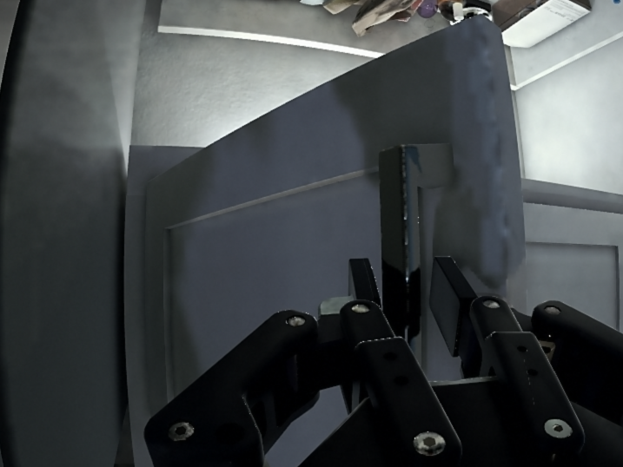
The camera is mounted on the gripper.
**Estimate the distance from the camera to the surface at x=191, y=159.**
37.6 cm

**the depth at the surface at x=112, y=23?**
31.2 cm

**Distance from camera to the surface at x=463, y=268: does it exceed 40 cm?**
no

